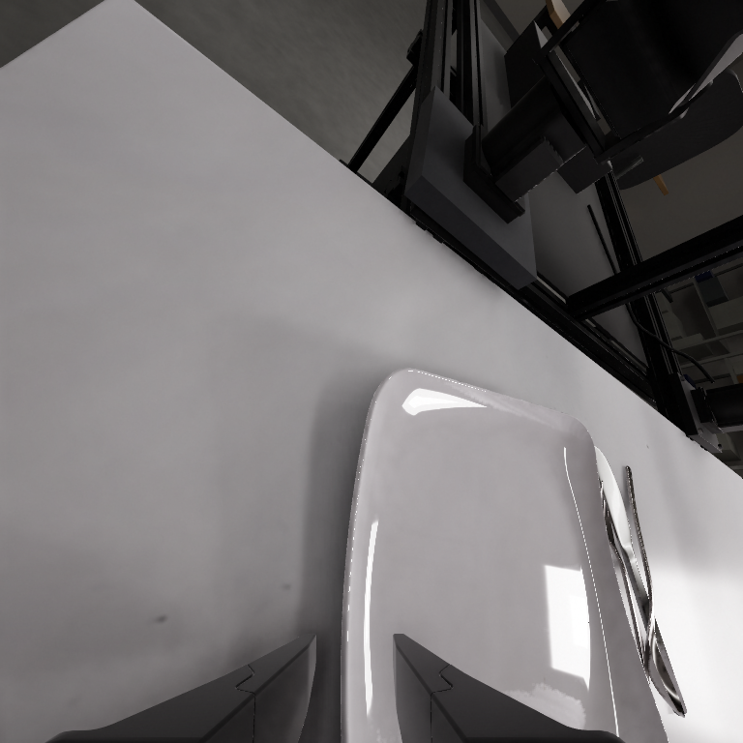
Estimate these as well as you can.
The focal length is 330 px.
The camera depth at the silver spoon is 0.231 m.
The camera depth at the spot at 687,685 is 0.288 m.
The camera depth at the spot at 589,29 is 0.175 m.
The camera depth at the spot at 229,353 is 0.145 m.
Going by the hand-eye camera, the hand must shift toward the silver spoon down.
For alignment with the silver spoon, the direction of travel is right.
Depth aside, aligning with the spot at 589,29 needs a move of 0.123 m right and 0.286 m up.
